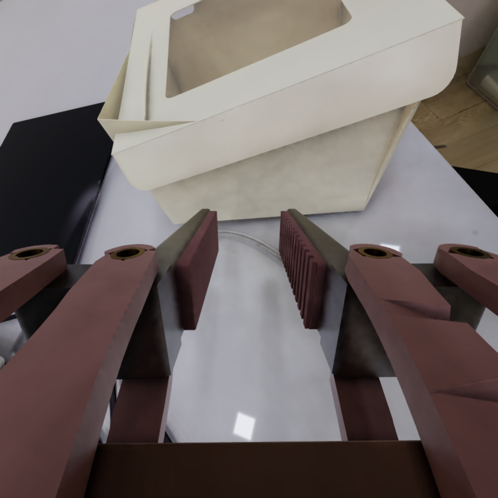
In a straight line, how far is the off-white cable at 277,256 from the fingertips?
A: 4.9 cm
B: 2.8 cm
A
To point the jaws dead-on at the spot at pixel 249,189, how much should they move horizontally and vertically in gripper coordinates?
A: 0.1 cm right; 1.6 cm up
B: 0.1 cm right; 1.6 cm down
A
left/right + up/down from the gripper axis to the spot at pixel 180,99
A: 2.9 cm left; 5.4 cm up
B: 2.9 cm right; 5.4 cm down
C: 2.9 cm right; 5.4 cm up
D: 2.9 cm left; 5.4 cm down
A
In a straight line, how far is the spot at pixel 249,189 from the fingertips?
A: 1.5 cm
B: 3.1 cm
B
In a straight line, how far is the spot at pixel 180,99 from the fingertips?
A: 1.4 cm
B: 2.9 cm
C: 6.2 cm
C
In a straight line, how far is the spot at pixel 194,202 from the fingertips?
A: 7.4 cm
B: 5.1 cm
B
